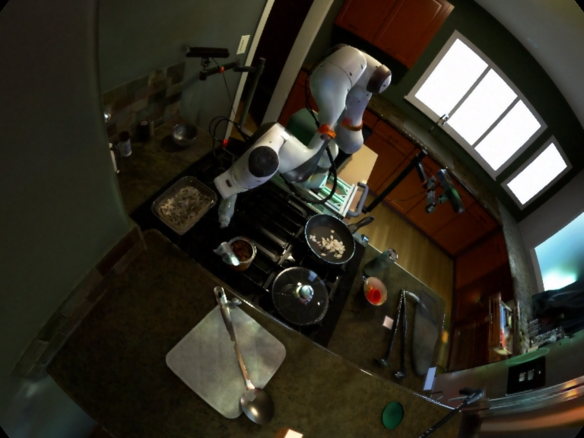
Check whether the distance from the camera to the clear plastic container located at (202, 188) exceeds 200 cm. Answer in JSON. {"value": false}
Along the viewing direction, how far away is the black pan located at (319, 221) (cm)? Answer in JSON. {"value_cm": 91.7}
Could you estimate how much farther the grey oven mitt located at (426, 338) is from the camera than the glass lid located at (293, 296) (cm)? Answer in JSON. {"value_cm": 14.5}
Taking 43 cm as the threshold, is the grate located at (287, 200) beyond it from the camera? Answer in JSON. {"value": true}
